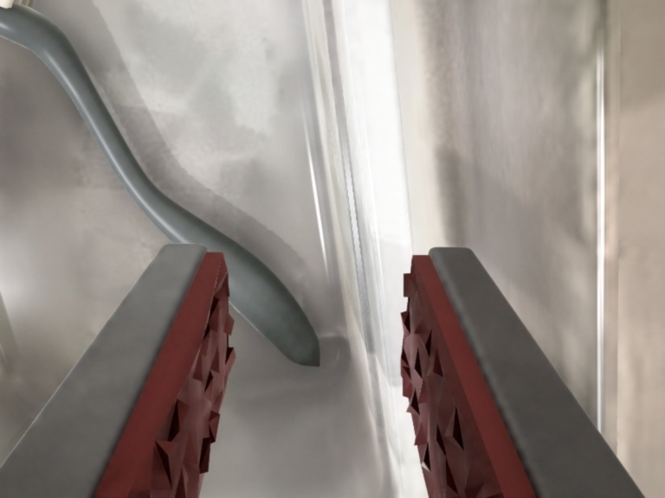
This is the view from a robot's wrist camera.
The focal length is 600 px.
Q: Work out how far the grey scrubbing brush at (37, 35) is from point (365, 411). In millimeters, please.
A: 193
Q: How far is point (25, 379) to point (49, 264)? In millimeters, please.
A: 62
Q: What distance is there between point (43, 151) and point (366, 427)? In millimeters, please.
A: 181
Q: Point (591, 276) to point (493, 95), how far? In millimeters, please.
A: 76
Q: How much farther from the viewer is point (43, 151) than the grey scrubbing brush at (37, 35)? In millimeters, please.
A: 35
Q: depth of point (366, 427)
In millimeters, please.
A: 239
